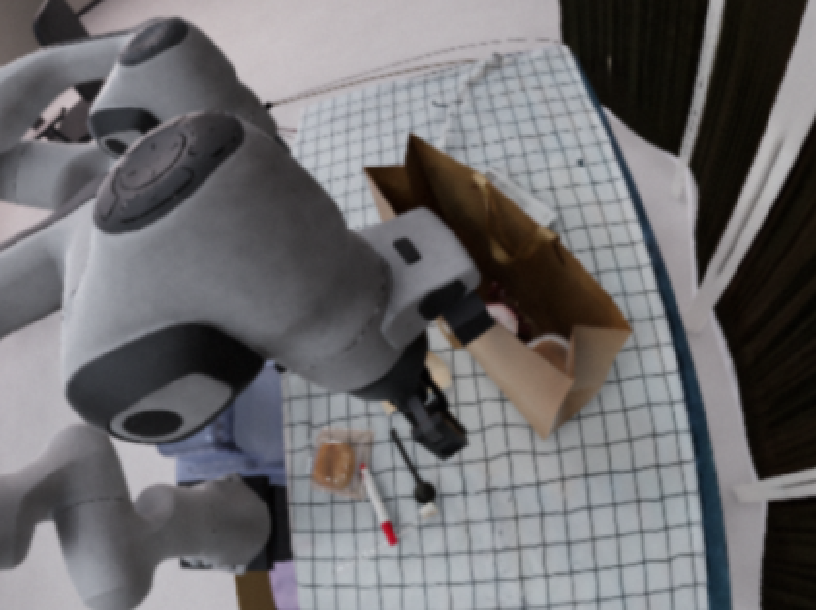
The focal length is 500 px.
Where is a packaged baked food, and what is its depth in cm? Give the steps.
Location: (345, 448)
Endpoints: (332, 495), (350, 428)
Span in pixels = sqrt((350 - 332)^2 + (495 - 428)^2) = 69 px
True span ≈ 11.7 cm
Depth = focal length * true span / span in pixels = 500 * 11.7 / 69 = 84.8 cm
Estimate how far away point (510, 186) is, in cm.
87.5
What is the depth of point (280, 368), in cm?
31.4
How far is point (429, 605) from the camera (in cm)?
73.3
